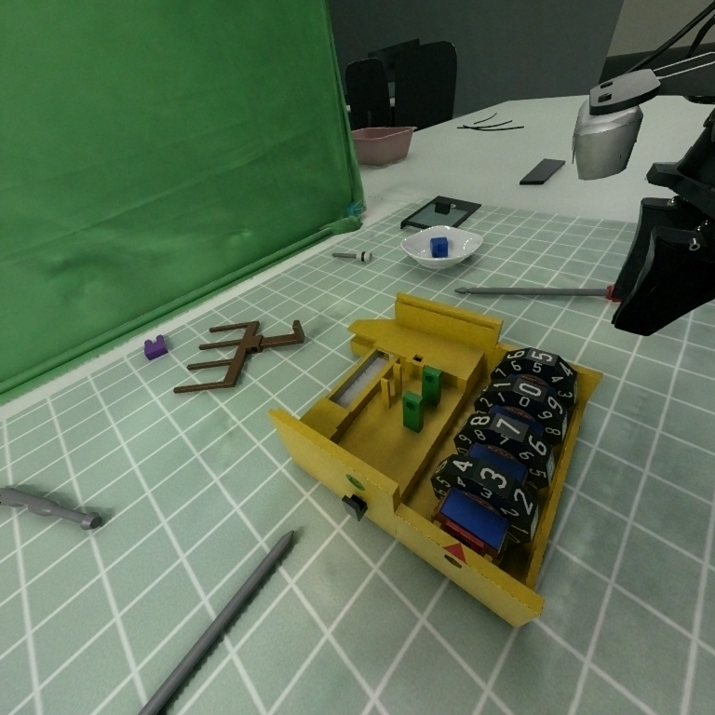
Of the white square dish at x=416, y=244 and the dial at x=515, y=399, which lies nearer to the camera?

the dial

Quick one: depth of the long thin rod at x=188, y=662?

18.1 centimeters

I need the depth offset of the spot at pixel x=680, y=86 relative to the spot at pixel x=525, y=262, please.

-35.8 centimeters

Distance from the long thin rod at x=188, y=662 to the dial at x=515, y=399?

27.2 centimeters

